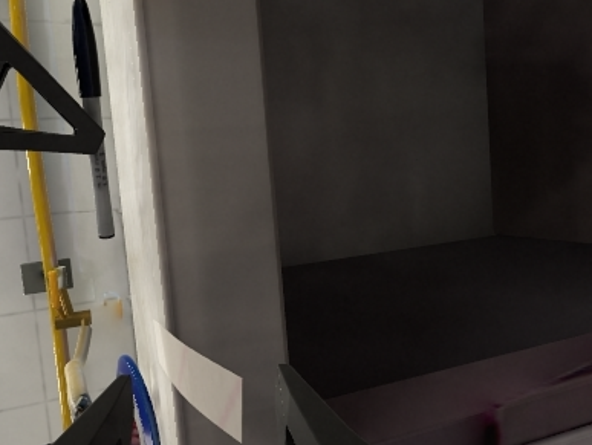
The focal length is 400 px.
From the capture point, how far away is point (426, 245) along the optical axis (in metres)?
0.931

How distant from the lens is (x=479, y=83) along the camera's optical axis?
96.8 cm

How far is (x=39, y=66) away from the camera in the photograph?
175 mm

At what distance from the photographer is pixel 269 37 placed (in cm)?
73.9

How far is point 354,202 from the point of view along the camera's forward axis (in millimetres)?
843

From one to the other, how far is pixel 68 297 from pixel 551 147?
92.0 cm

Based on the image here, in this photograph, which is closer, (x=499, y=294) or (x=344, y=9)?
(x=499, y=294)

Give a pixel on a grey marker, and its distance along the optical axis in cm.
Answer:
(101, 175), 21.8 cm

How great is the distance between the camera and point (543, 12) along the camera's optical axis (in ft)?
2.794

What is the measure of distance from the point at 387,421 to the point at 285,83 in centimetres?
65.8

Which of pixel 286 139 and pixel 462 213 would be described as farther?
pixel 462 213

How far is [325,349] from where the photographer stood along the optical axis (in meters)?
0.398

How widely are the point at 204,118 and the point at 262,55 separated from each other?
0.032 meters

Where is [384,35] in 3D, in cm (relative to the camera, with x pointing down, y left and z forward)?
(-38.0, -16.1, 85.1)

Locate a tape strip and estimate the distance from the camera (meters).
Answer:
(179, 366), 0.121 meters

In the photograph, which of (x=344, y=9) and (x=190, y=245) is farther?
(x=344, y=9)

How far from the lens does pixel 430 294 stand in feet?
1.864

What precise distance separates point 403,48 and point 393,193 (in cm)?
29.8

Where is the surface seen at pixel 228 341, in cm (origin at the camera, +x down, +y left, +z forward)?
(4.2, 2.6, 14.2)
